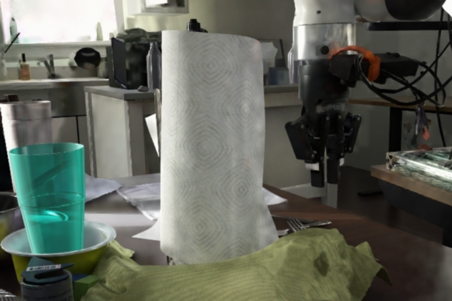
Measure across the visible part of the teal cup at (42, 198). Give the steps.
Physical size: about 7.8 cm
Edges: (17, 200), (85, 196)
Apparent size = sqrt((85 - 17)^2 + (200 - 196)^2) = 68 px
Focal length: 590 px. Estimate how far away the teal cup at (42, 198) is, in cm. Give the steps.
Depth = focal length * physical size / apparent size = 590 * 7.8 / 68 = 67.7 cm
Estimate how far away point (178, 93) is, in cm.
69.0
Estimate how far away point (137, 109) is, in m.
2.225
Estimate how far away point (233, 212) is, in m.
0.699
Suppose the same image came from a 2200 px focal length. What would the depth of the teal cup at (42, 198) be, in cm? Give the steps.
Depth = focal length * physical size / apparent size = 2200 * 7.8 / 68 = 252.4 cm
